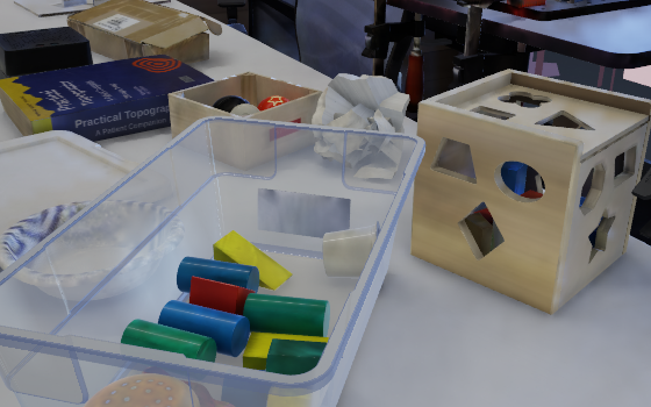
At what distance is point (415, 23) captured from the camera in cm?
106.8

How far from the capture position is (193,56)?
4.090 feet

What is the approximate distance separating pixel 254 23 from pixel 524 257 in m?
1.811

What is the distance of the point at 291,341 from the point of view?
48.2 centimetres

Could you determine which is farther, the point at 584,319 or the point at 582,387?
the point at 584,319

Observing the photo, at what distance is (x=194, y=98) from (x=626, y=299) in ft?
1.810

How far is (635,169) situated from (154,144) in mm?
553

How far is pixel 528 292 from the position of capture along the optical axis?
1.939 ft

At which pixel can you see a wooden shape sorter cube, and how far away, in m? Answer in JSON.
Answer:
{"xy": [612, 145], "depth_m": 0.569}

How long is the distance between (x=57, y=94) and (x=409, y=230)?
0.505 meters

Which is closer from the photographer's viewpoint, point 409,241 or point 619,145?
point 619,145

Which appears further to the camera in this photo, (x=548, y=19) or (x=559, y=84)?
(x=548, y=19)

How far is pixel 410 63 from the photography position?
1096 millimetres

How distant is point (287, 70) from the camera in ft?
3.988

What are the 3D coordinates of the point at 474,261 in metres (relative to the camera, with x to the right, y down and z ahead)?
(0.124, 0.048, 0.619)

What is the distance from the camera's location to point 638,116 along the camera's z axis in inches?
23.99

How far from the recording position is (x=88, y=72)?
1031mm

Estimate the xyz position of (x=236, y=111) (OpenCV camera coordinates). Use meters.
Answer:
(-0.100, -0.104, 0.844)
